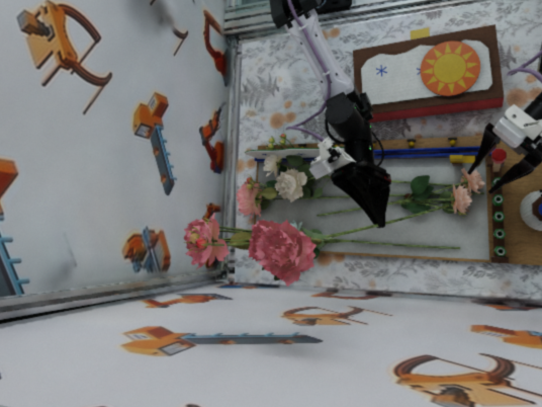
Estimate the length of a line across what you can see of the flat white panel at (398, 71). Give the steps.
Actual span: about 11.7 cm
Edges: (396, 54), (402, 101)
Span in pixels = sqrt((402 - 396)^2 + (101 - 54)^2) = 47 px
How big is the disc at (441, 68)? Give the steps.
Actual span: about 12.8 cm
Edges: (420, 68), (480, 68)
Span in pixels = 480 - 420 = 60 px
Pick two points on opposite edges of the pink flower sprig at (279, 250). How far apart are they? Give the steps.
Actual span: about 7.3 cm
Edges: (278, 280), (281, 223)
Span in pixels = sqrt((281 - 278)^2 + (280 - 223)^2) = 57 px
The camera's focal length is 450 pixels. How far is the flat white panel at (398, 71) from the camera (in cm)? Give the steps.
Distance = focal length * actual span / span in pixels = 450 * 11.7 / 47 = 112.0 cm
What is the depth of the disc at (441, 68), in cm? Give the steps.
Distance = focal length * actual span / span in pixels = 450 * 12.8 / 60 = 96.0 cm
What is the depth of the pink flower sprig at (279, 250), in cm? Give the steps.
Distance = focal length * actual span / span in pixels = 450 * 7.3 / 57 = 57.6 cm
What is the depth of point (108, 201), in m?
0.936
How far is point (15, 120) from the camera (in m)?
0.754
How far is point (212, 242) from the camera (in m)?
0.598
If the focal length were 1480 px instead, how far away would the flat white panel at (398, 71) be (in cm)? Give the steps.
Distance = focal length * actual span / span in pixels = 1480 * 11.7 / 47 = 368.4 cm
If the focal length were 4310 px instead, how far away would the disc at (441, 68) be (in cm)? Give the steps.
Distance = focal length * actual span / span in pixels = 4310 * 12.8 / 60 = 919.5 cm
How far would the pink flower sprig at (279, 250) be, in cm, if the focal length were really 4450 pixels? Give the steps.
Distance = focal length * actual span / span in pixels = 4450 * 7.3 / 57 = 569.9 cm
